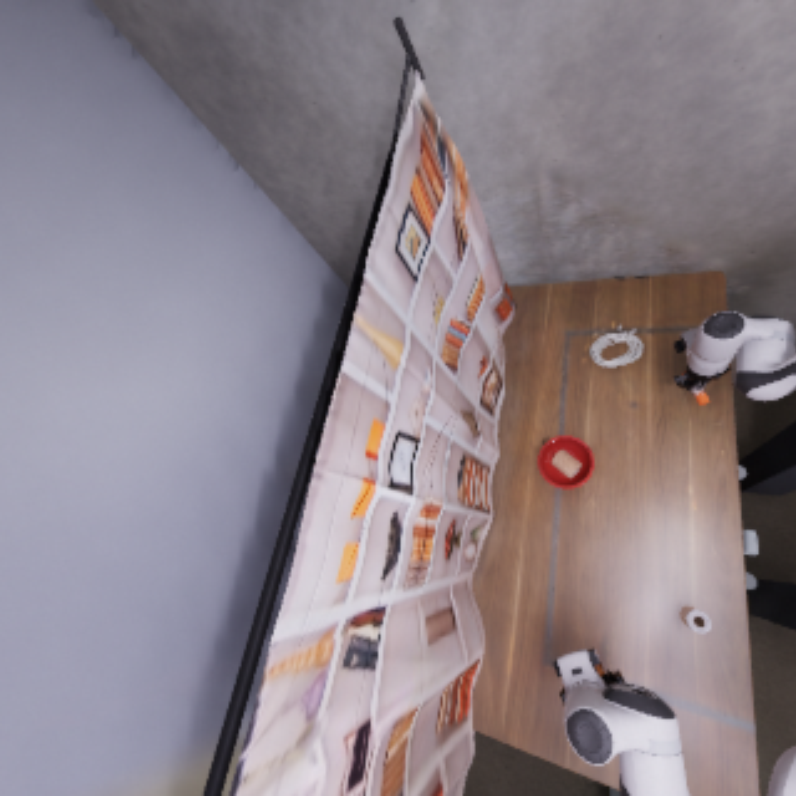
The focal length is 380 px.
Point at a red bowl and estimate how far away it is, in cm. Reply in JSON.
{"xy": [580, 453], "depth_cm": 121.9}
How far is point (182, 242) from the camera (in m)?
1.176
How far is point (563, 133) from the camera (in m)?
0.972
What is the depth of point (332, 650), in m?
0.578
